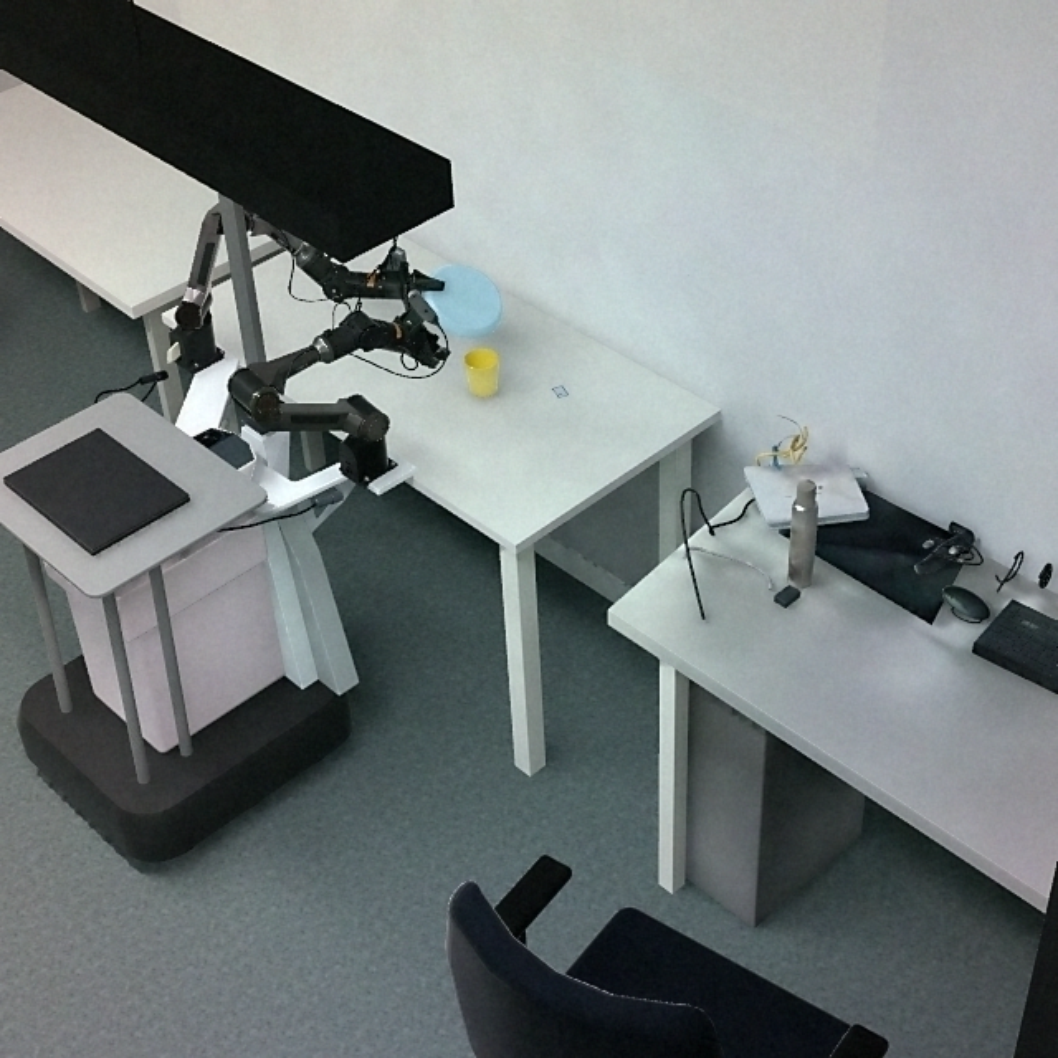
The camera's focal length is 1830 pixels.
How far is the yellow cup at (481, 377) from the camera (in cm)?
401.0
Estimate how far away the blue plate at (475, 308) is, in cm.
404.9
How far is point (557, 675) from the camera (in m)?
4.333
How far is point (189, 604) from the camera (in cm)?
374.0
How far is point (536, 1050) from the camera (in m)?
2.518
